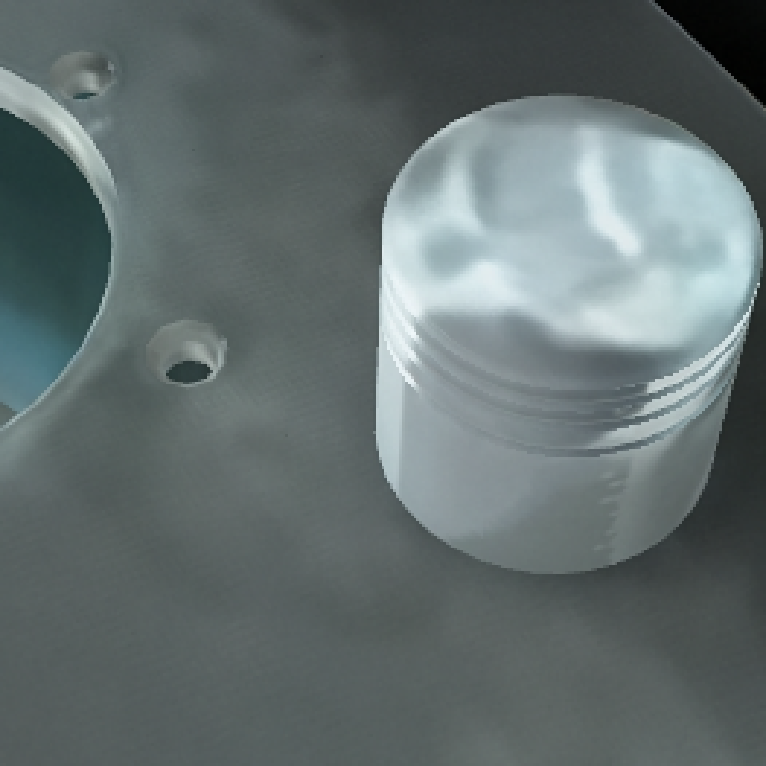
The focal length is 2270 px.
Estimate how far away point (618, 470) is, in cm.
27.0
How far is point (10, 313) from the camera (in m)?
0.557
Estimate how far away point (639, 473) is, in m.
0.273
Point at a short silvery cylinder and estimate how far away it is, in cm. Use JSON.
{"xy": [560, 286], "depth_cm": 26.2}
